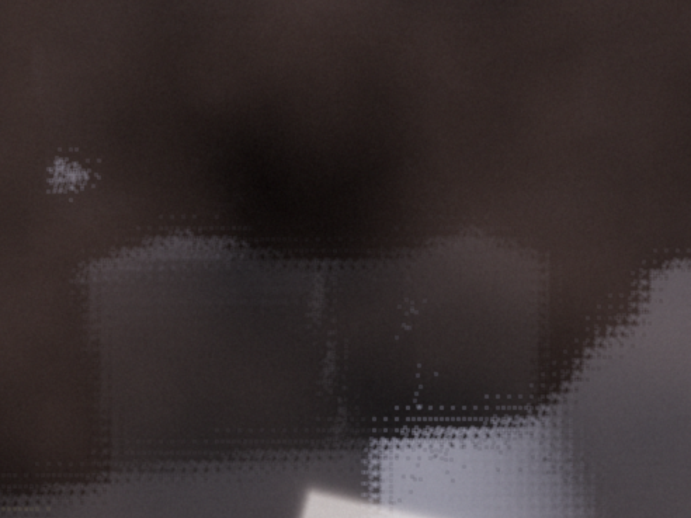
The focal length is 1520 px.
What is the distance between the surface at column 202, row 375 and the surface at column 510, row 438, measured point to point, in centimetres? approx. 2.0 cm
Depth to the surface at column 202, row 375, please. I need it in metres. approx. 0.095 m
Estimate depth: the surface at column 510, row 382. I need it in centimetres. approx. 9.4 cm
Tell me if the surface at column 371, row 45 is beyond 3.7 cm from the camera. yes
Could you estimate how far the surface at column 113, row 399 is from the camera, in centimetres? approx. 9.5 cm
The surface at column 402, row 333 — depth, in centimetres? approx. 9.3 cm
